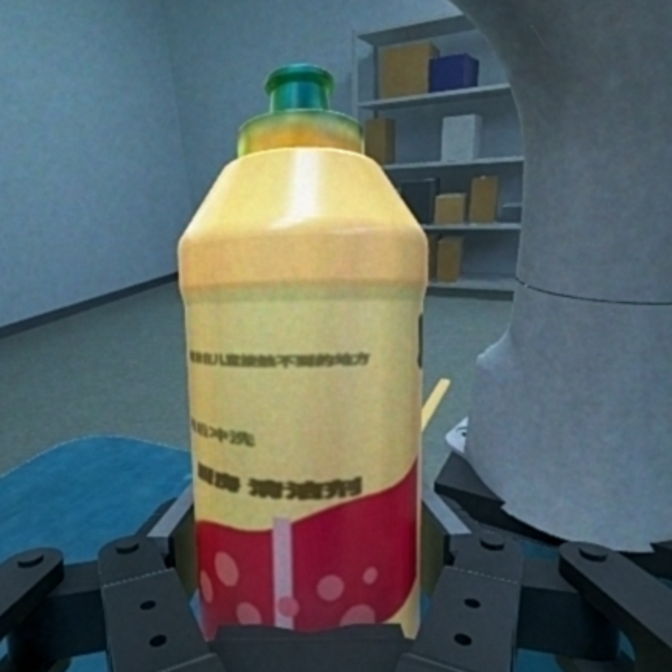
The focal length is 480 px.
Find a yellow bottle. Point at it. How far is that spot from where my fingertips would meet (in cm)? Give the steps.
Where the fingertips would meet: at (307, 512), depth ≈ 14.6 cm
Yellow bottle: at (297, 406), depth ≈ 9.3 cm
Forward = object depth − fingertip depth = 9.3 − 14.6 = -5.3 cm
Right of the fingertips ≈ -0.3 cm
Down from the fingertips ≈ -3.7 cm
Distance = √(forward² + right² + down²) = √((-5.3)² + (-0.3)² + (-3.7)²) = 6.5 cm
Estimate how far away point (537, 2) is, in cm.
20.4
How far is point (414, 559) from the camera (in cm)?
11.1
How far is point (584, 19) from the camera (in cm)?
19.8
